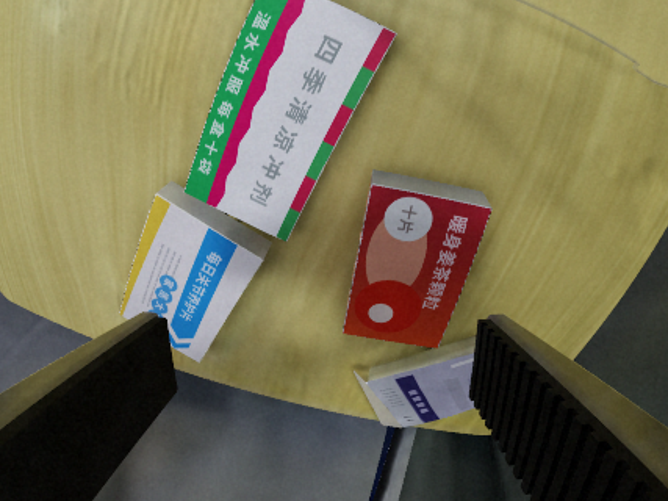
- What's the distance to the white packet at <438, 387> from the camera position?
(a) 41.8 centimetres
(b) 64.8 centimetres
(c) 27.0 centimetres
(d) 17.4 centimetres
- (c) 27.0 centimetres
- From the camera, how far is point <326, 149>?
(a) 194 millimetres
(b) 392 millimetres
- (a) 194 millimetres
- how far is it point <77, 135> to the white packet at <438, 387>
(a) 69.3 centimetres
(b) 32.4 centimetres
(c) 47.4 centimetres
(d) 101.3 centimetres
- (b) 32.4 centimetres
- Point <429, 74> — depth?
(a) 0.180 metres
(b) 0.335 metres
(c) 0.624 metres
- (a) 0.180 metres
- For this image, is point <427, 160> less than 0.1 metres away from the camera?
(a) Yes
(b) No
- (b) No
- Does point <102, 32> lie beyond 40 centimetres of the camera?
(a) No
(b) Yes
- (a) No
